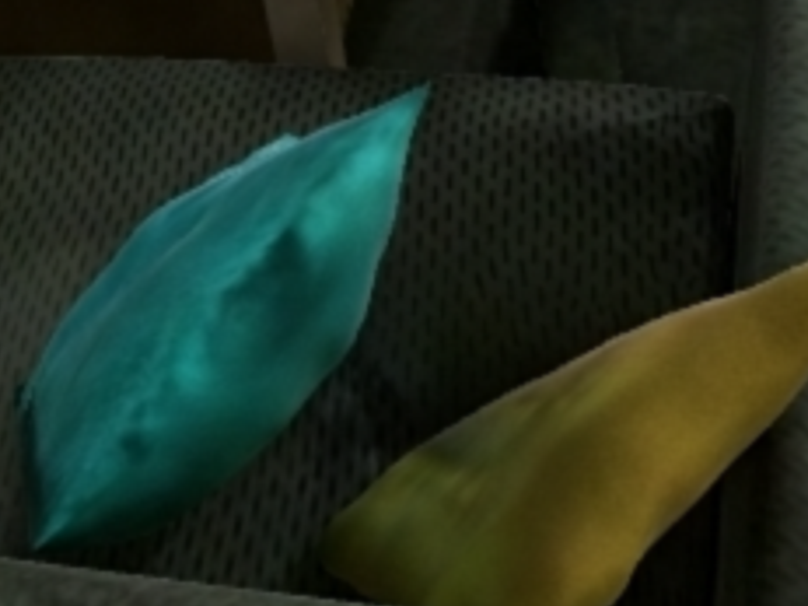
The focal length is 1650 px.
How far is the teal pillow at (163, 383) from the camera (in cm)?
80.4
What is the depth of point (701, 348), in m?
0.73
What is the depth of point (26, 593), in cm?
64.7
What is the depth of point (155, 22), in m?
1.59
